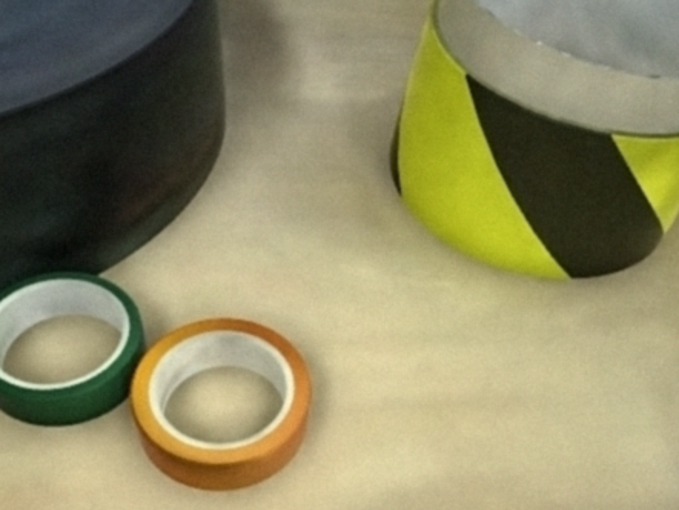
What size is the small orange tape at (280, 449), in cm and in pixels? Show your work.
True size ~ 3.4 cm
Edges: (130, 404), (309, 404)
Apparent size = 309 - 130 = 179 px
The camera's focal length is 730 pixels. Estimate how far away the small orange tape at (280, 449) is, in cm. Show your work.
Distance = focal length * true size / apparent size = 730 * 3.4 / 179 = 13.9 cm
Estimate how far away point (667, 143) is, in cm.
15.7
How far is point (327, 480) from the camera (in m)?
0.148
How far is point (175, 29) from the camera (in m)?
0.149
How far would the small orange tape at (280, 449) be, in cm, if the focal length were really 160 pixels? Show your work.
Distance = focal length * true size / apparent size = 160 * 3.4 / 179 = 3.0 cm
